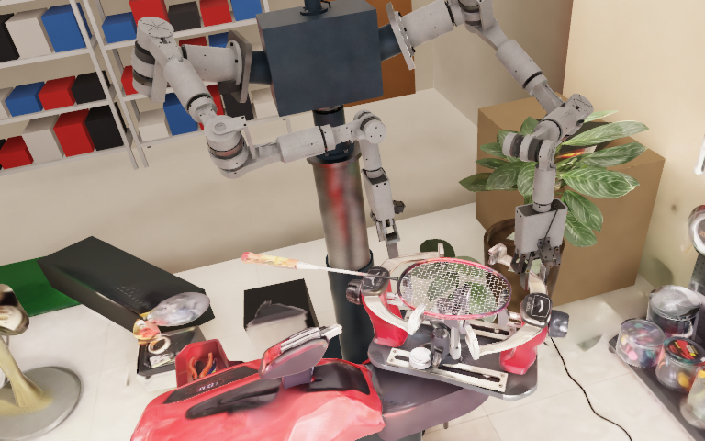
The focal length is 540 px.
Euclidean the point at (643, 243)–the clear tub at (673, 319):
48 centimetres.
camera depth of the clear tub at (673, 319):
213 centimetres.
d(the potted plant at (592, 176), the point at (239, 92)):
119 centimetres.
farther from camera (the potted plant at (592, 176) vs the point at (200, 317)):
The point at (200, 317).
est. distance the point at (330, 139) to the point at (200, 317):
191 centimetres.
